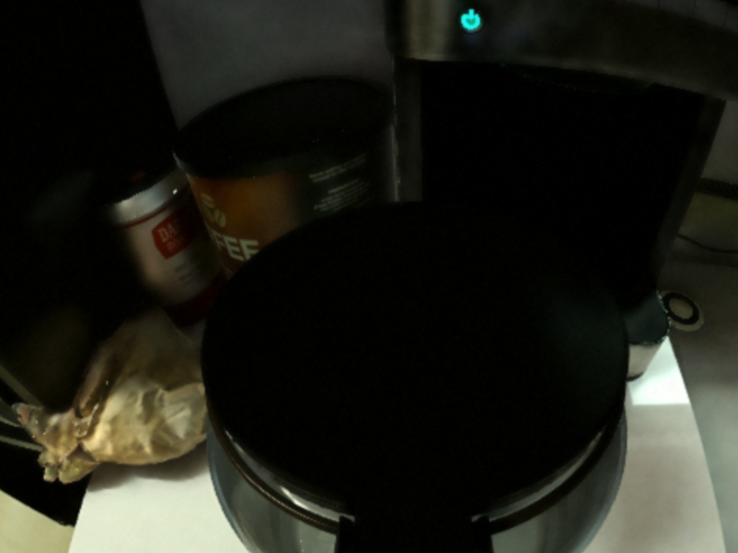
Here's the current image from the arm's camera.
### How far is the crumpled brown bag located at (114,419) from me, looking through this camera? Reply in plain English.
The z-distance from the camera to the crumpled brown bag located at (114,419) is 25.7 cm.

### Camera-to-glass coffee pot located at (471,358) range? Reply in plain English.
The distance from the camera to the glass coffee pot located at (471,358) comes out to 9.5 cm.

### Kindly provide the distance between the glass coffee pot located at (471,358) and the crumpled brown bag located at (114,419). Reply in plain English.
The glass coffee pot located at (471,358) and the crumpled brown bag located at (114,419) are 26.7 cm apart.

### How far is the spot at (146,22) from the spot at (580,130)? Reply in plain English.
The spot at (146,22) and the spot at (580,130) sit about 43.4 cm from each other.

